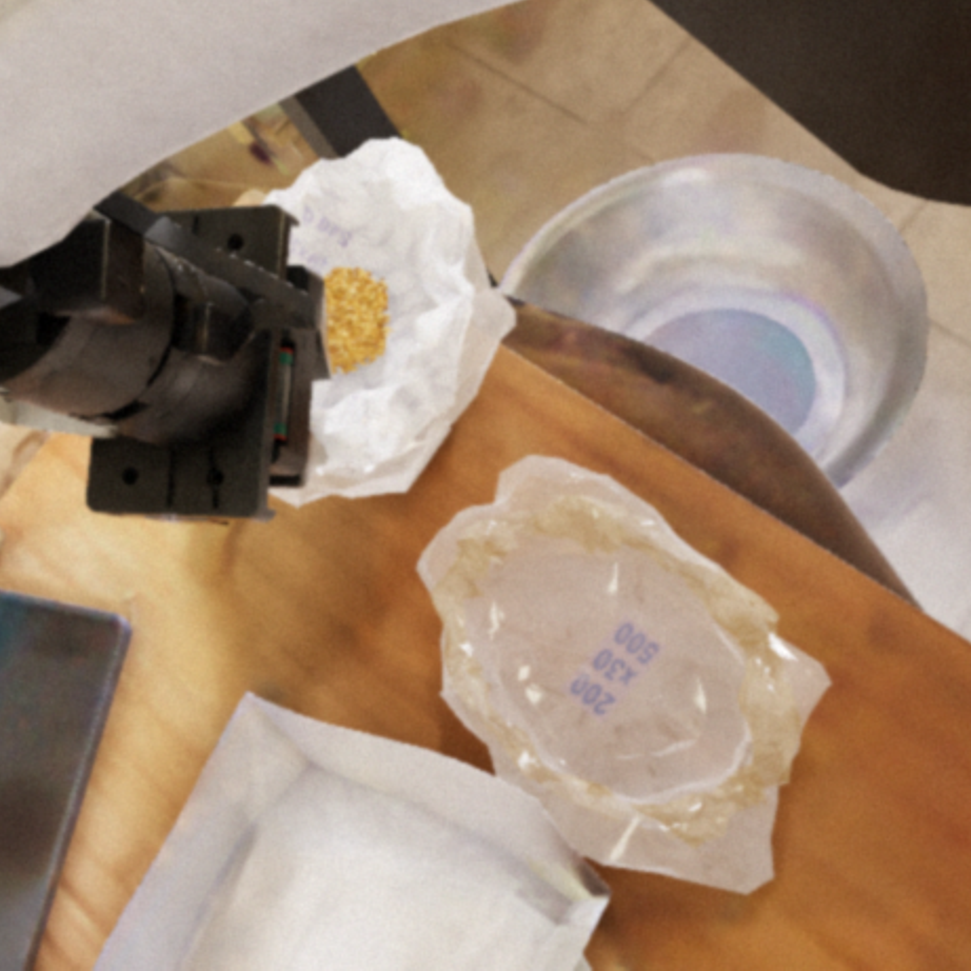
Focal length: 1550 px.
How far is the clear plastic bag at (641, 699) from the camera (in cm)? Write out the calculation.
Actual size ≈ 15.2 cm
Endpoints: (450, 522), (773, 821)
Size in the image = sqrt((773 - 450)^2 + (821 - 522)^2) = 440 px
Depth = focal length * actual size / size in the image = 1550 * 15.2 / 440 = 53.5 cm
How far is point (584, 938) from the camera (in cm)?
49.5
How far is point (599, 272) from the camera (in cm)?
134.4
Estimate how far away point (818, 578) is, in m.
0.539
